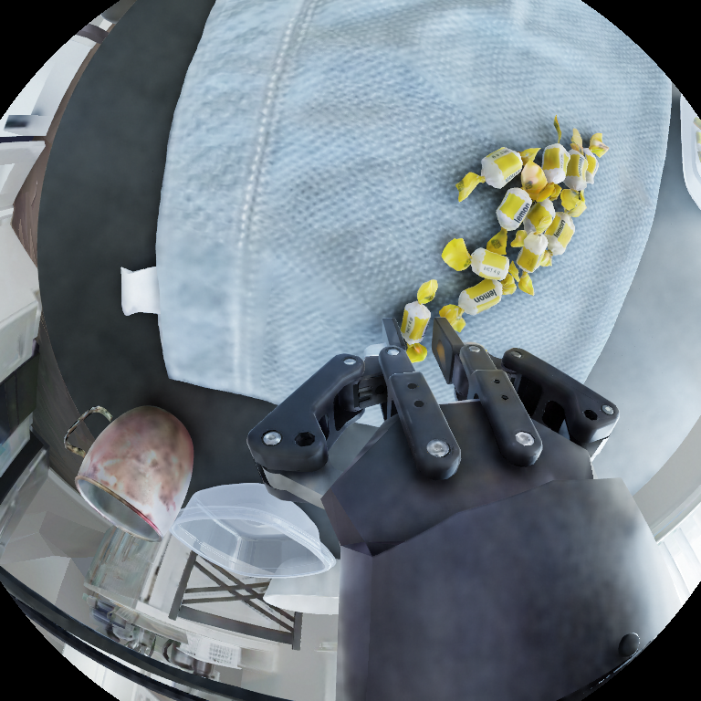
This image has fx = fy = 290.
Q: What's the depth of the chair near (291, 639) in this frame?
(1) 615 millimeters
(2) 343 millimeters
A: 1
Q: What's the 3D distance the chair near (291, 639) to the spot at pixel (171, 162)?
(1) 687 millimeters
(2) 1200 millimeters
A: 2
Q: What distance is there between the spot at pixel (122, 246) and the empty clear plastic container near (262, 527)?
(1) 702 millimeters
(2) 1453 millimeters
(3) 339 millimeters
A: 3
Q: What's the range from the camera to the spot at pixel (368, 349)?
(1) 133 millimeters
(2) 223 millimeters
(3) 625 millimeters
(4) 373 millimeters
A: 1
